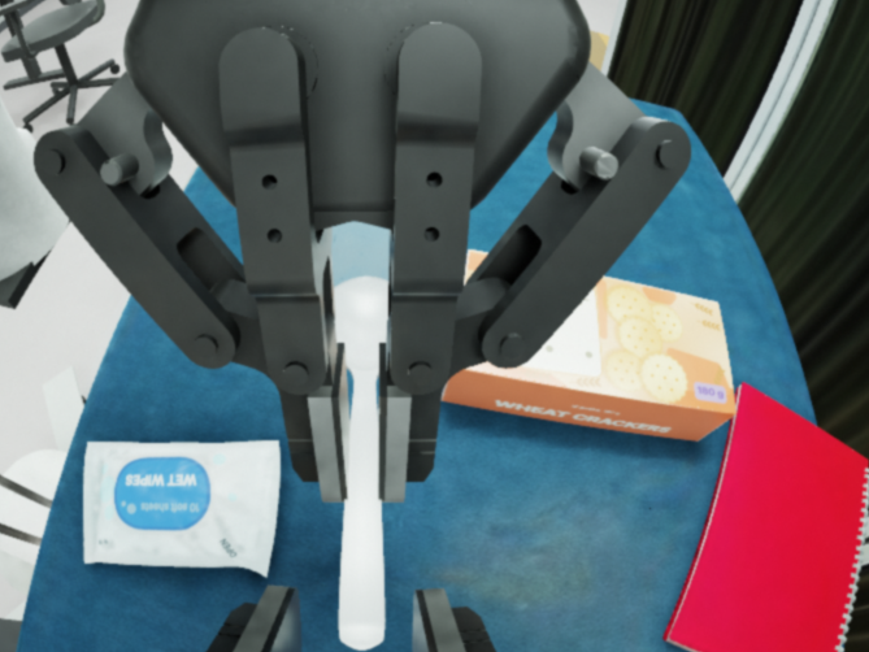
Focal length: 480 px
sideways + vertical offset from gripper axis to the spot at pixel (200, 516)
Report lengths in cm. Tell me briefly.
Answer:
Move the gripper 9.8cm to the left and 3.3cm down.
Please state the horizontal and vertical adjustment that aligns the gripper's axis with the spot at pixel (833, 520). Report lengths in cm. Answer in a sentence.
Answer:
It's 36.0cm to the right and 8.1cm down in the gripper's frame.
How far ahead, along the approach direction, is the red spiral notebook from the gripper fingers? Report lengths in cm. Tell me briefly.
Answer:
14.2cm more.
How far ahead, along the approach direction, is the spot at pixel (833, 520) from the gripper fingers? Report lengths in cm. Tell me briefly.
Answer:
14.3cm more.
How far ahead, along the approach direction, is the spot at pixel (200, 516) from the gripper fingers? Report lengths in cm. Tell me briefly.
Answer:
16.1cm more.
